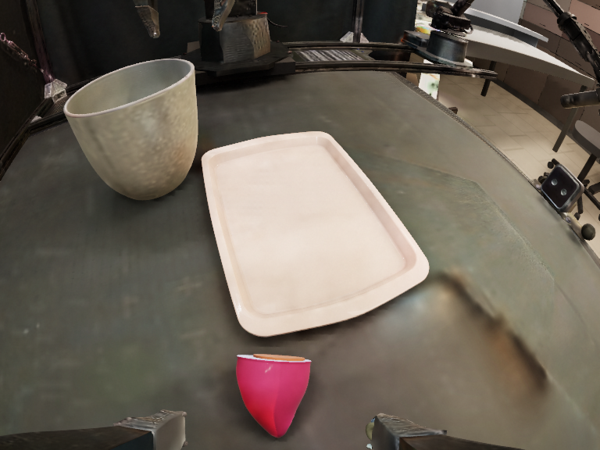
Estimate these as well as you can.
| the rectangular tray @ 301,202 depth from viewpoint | 27 cm. |
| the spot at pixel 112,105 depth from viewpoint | 26 cm. |
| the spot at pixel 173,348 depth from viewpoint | 18 cm. |
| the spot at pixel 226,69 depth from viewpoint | 42 cm. |
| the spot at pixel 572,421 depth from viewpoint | 13 cm. |
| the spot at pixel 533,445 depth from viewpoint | 12 cm. |
